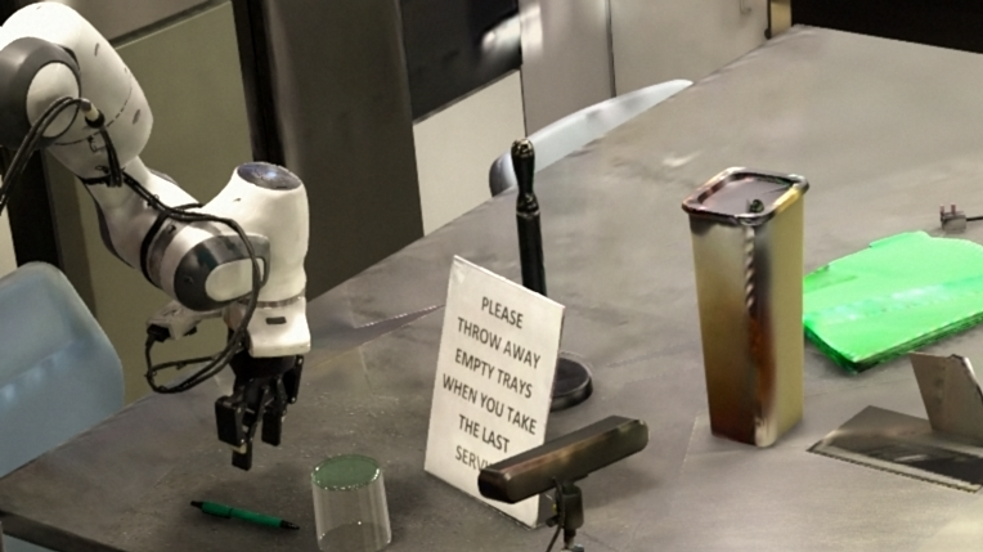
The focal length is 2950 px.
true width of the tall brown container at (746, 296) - 0.4 feet
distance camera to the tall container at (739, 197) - 10.9 feet
